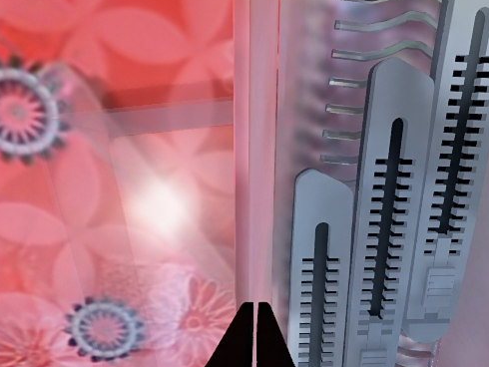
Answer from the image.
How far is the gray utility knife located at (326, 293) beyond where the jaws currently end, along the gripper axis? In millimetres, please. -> 31
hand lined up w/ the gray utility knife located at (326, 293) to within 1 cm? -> No
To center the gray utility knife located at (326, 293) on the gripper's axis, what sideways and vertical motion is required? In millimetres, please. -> right: 28; down: 19
